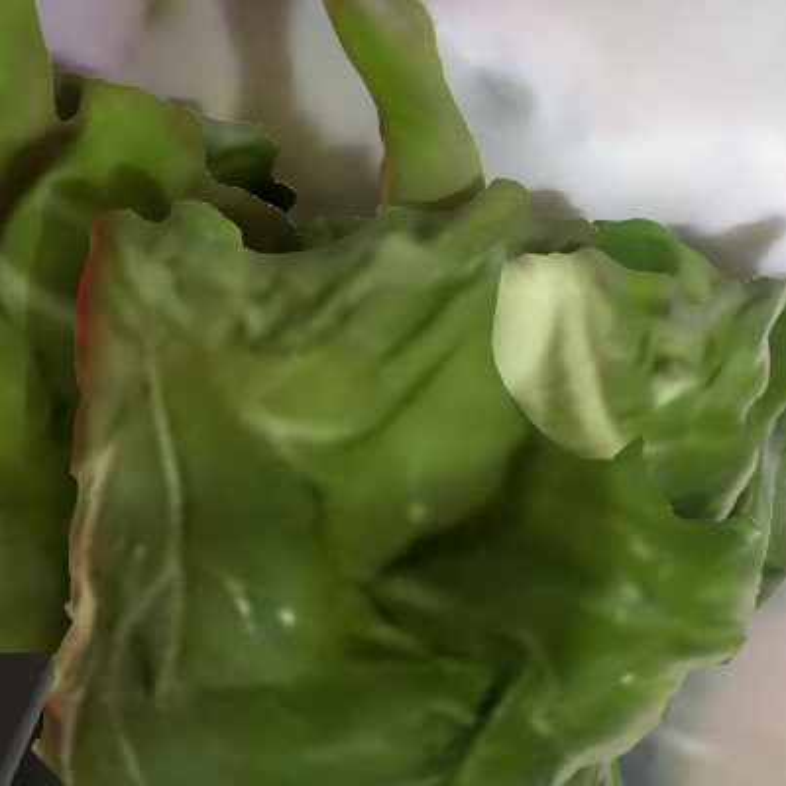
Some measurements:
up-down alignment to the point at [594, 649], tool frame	1.3 inches down
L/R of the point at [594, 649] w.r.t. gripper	Right
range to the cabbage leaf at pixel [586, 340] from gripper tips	2.0 inches
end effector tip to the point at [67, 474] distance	3.8 inches
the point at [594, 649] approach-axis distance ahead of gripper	1.7 inches
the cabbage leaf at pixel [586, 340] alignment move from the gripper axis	0.6 inches to the right, 0.7 inches up
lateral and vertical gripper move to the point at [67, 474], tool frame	2.5 inches to the left, 0.7 inches down
